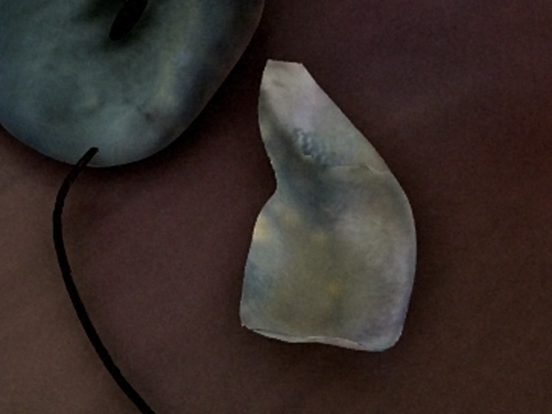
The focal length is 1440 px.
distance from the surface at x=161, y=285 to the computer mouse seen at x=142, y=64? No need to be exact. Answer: 0.05 metres
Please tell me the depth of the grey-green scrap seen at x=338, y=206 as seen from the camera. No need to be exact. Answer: 0.32 metres
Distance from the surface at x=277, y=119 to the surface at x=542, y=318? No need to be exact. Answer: 0.07 metres
